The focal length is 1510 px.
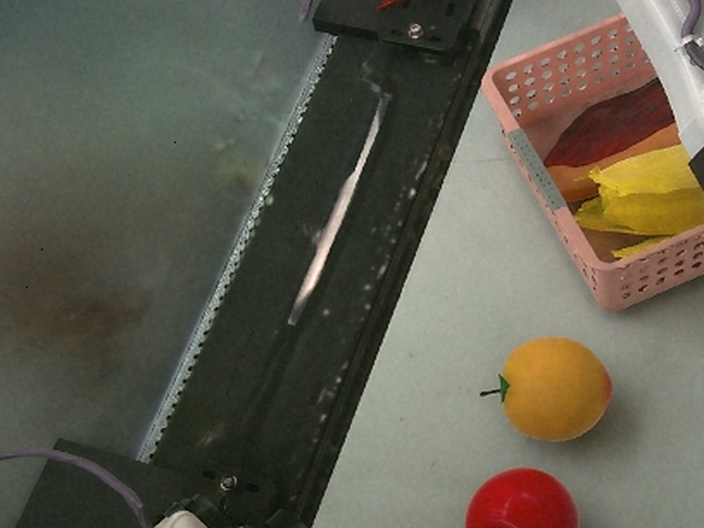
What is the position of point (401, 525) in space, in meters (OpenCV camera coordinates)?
(0.036, 0.190, 1.103)

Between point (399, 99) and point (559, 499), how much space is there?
0.42 m

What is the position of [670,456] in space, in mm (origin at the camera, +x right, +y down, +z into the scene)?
(231, 140, 1100)

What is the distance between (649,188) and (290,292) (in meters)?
0.30

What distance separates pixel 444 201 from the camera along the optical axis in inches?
48.94

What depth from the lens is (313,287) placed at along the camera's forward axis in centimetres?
121.6

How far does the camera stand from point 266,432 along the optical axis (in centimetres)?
115.5

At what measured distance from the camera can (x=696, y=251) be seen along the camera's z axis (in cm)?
112.7

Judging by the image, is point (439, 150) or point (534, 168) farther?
point (439, 150)

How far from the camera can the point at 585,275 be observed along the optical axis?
3.823 feet

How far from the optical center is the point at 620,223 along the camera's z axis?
1169mm

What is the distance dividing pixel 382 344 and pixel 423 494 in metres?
0.13

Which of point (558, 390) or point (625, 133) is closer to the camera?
point (558, 390)

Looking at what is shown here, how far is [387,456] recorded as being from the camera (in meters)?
1.13

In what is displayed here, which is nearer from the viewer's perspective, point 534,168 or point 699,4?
point 699,4

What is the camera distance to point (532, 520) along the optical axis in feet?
3.31

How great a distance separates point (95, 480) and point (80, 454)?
26mm
